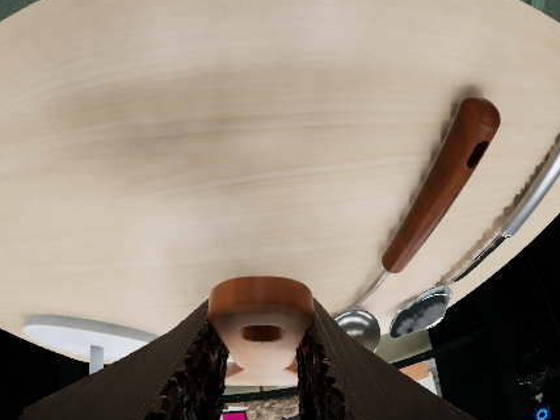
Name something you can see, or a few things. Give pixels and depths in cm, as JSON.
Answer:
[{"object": "metal utensil", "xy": [422, 316], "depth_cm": 35.4}, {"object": "ladle", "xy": [420, 221], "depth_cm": 13.4}]

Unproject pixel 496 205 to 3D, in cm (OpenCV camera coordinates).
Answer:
(16.3, -0.3, 17.1)

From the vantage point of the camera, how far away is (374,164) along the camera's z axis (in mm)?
116

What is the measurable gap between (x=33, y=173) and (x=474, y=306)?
5.308 feet

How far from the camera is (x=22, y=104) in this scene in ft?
0.20

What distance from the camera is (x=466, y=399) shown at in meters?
0.88

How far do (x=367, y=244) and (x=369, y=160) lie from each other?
3.06 inches

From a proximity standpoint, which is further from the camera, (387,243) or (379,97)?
(387,243)

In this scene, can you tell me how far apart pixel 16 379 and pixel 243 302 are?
1.70 metres

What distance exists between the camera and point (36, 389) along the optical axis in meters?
0.84

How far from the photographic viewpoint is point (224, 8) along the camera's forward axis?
0.194 feet

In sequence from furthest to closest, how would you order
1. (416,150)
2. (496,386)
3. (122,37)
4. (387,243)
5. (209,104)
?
(496,386)
(387,243)
(416,150)
(209,104)
(122,37)

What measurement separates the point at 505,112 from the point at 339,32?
9.5 cm

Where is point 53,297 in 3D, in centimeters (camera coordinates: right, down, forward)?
(-19.1, 7.5, 17.9)

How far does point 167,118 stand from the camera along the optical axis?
0.271 feet

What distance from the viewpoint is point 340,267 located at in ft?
0.64

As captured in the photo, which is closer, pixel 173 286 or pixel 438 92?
pixel 438 92

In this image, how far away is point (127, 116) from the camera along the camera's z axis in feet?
0.26
